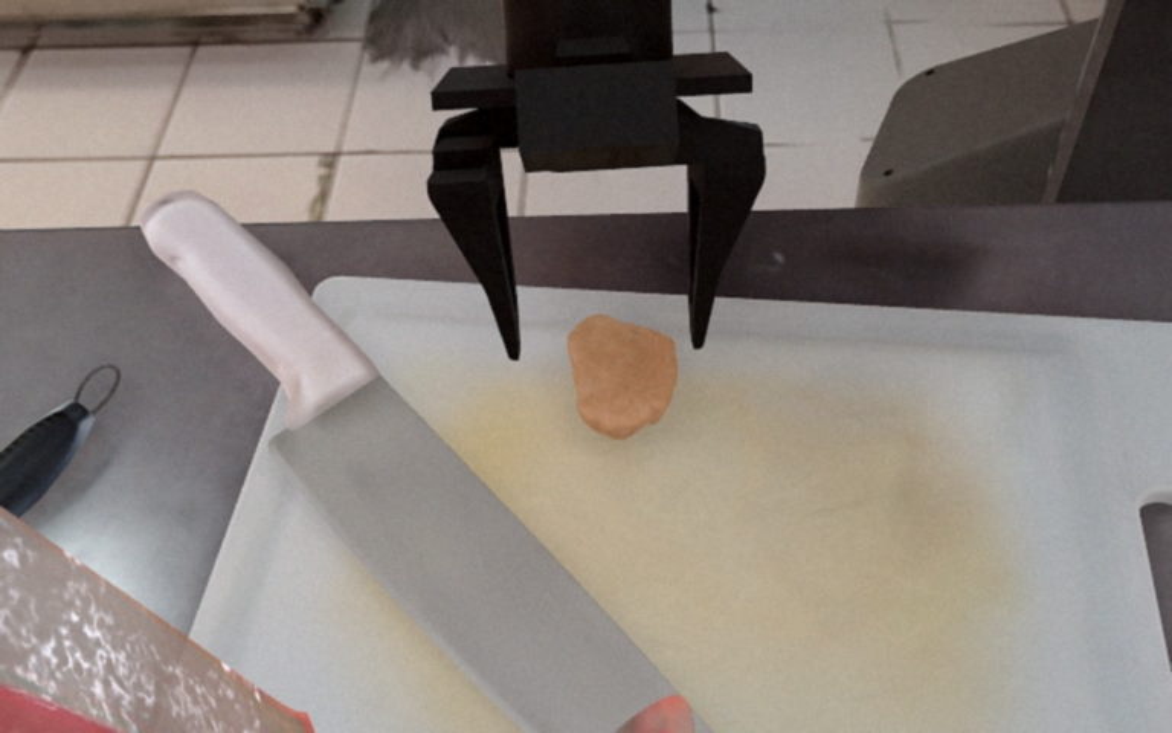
The flat tan chicken at 629,379 is approximately 3.8 cm in width.
The estimated depth of the flat tan chicken at 629,379 from the camera is 43.2 cm.
In this image, the depth of the white handled kitchen knife at 556,626 is roughly 38.0 cm.
A string stretched from the flat tan chicken at 629,379 to the knife sharpening steel at 37,458 would measure 21.7 cm.
From the look of it, the knife sharpening steel is 42.9 cm from the camera.
